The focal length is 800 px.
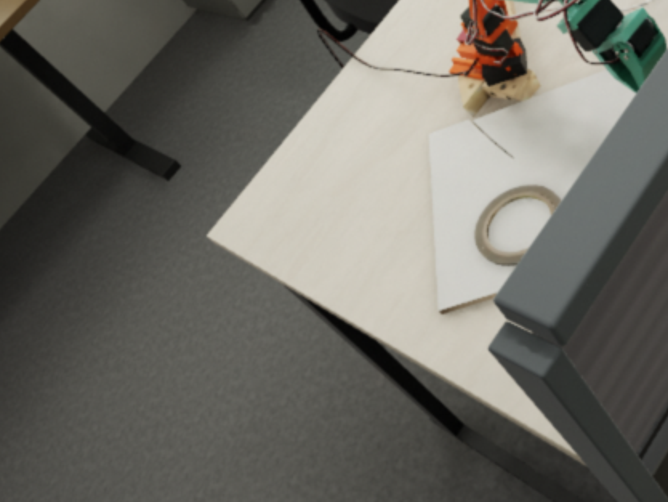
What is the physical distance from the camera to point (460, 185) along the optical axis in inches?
38.69

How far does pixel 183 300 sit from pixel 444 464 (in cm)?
104.1

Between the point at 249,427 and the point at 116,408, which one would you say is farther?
the point at 116,408

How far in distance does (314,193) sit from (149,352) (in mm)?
1333

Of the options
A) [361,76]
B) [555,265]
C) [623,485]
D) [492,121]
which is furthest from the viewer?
[361,76]

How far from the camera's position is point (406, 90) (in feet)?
3.808

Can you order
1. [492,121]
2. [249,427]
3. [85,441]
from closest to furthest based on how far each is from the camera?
1. [492,121]
2. [249,427]
3. [85,441]

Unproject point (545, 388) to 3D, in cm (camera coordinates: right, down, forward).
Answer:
(12.0, 7.8, 44.7)

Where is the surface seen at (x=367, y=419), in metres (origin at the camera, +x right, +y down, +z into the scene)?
(0.076, 0.376, 1.788)

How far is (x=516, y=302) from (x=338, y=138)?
30.48 inches

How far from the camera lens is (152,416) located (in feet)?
7.113

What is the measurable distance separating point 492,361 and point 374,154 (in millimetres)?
398

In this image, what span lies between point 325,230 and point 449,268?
225mm

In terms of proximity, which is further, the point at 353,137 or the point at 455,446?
the point at 455,446

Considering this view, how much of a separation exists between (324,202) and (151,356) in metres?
1.341

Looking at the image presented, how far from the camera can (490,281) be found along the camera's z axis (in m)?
0.876

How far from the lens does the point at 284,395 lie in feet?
6.431

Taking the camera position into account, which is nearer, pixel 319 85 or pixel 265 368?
pixel 265 368

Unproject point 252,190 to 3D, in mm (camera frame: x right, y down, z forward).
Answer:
(-123, -93, 1224)

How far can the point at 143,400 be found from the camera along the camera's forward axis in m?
2.224

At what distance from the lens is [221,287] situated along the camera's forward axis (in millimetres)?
2312

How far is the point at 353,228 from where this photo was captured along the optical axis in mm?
1057

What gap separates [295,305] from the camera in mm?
2112
